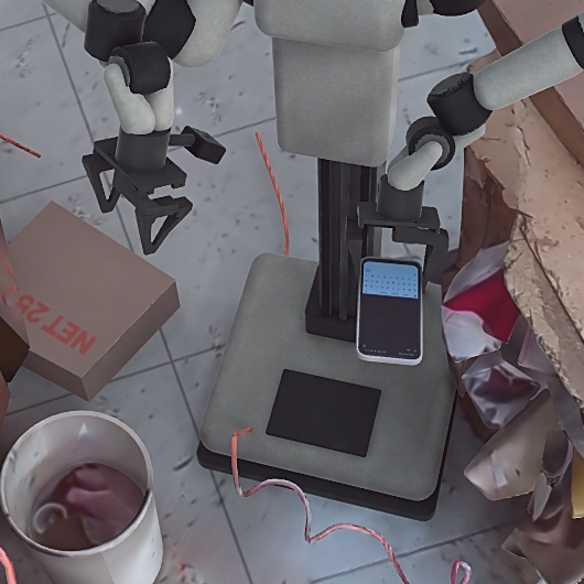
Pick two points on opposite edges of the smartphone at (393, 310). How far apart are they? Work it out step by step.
Real size: about 8.4 cm
Edges: (357, 310), (422, 310)
Size in the image = 422 - 357 = 65 px
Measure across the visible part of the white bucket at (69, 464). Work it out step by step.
Real size: about 27.3 cm
Edges: (6, 521), (155, 502)
Size in the image = sqrt((155 - 6)^2 + (521 - 502)^2) = 150 px
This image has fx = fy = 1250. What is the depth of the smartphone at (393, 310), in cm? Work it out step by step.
Distance from the camera = focal length * real size / size in the image = 1250 * 8.4 / 65 = 161.5 cm
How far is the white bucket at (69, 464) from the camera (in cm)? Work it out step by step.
Distance from the camera = focal length * real size / size in the image = 1250 * 27.3 / 150 = 227.5 cm
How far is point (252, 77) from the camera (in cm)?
326.6
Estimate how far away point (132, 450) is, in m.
2.375
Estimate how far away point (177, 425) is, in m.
2.724
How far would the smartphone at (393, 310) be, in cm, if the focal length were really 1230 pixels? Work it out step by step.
Distance from the camera = focal length * real size / size in the image = 1230 * 8.4 / 65 = 159.0 cm
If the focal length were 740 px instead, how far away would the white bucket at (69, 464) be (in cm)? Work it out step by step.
Distance from the camera = focal length * real size / size in the image = 740 * 27.3 / 150 = 134.7 cm
